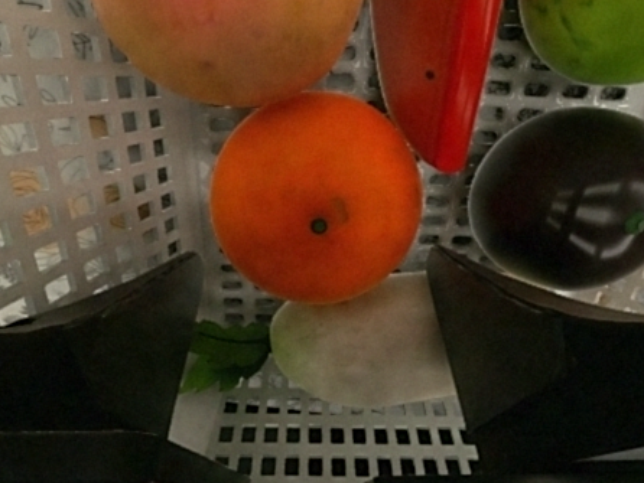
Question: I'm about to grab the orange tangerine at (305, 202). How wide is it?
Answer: 69 millimetres.

